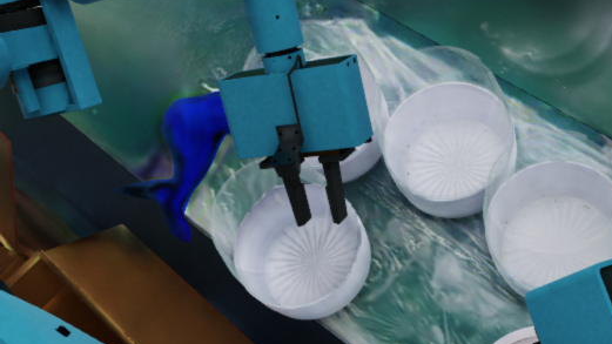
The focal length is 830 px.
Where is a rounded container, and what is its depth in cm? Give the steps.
Pixel: (444, 93)
Endpoints: (418, 49), (473, 214)
Span in the image = sqrt((473 - 418)**2 + (214 - 49)**2) = 174 px
True span ~ 21.0 cm
Depth = focal length * true span / span in the image = 830 * 21.0 / 174 = 100.2 cm
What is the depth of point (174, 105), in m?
1.199
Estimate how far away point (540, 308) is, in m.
0.674
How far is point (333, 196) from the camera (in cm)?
85.5
